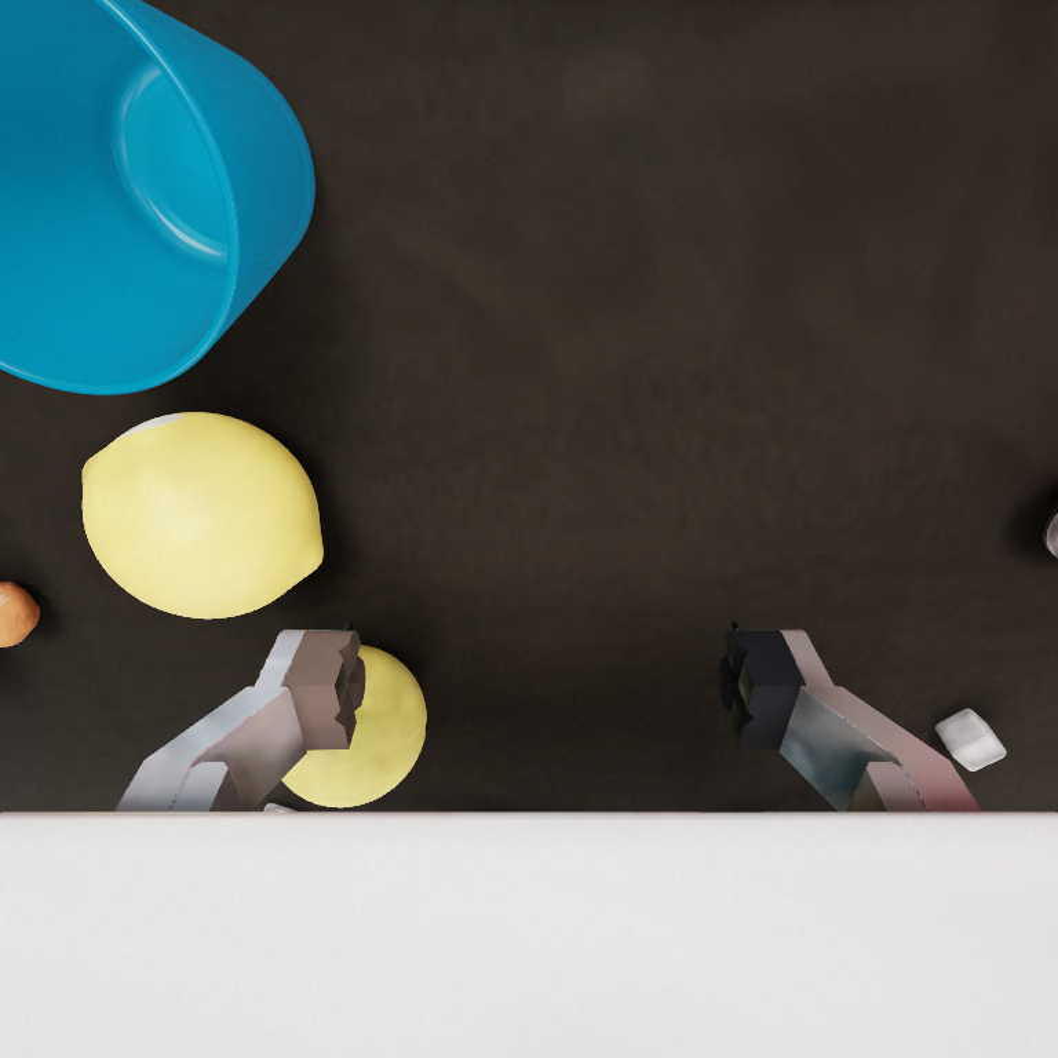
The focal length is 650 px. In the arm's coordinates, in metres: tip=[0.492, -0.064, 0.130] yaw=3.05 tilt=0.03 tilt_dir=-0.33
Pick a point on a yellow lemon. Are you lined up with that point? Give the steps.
Yellow lemon: pixel (227, 511)
Going straight down, the gripper lands at: (546, 426)
Offset right in the image ≈ -0.093 m
Offset up in the image ≈ -0.004 m
Image right, in the arm's axes = (cos(yaw), sin(yaw)) = (cos(3.05), sin(3.05)) = (-0.996, 0.091)
Image up, in the arm's axes = (-sin(yaw), cos(yaw)) = (-0.091, -0.996)
Move = offset right × image right + offset up × image up = -0.093 × (-0.996, 0.091) + (-0.004) × (-0.091, -0.996) = (0.093, -0.004) m
New position = tip + move = (0.492, -0.064) + (0.093, -0.004) = (0.585, -0.068) m
Distance to move = √(0.093² + (-0.004)²) = 0.093 m
Lined up (within 0.02 m)? 0.093 ≥ 0.02, so no
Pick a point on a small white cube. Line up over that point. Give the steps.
Small white cube: pixel (965, 744)
Going straight down, the gripper lands at: (546, 426)
Offset right in the image ≈ 0.191 m
Offset up in the image ≈ -0.145 m
Image right, in the arm's axes = (cos(yaw), sin(yaw)) = (cos(3.05), sin(3.05)) = (-0.996, 0.091)
Image up, in the arm's axes = (-sin(yaw), cos(yaw)) = (-0.091, -0.996)
Move = offset right × image right + offset up × image up = 0.191 × (-0.996, 0.091) + (-0.145) × (-0.091, -0.996) = (-0.177, 0.162) m
New position = tip + move = (0.492, -0.064) + (-0.177, 0.162) = (0.315, 0.098) m
Distance to move = √((-0.177)² + 0.162²) = 0.240 m
Lined up already (within 0.02 m)? 0.240 ≥ 0.02, so no
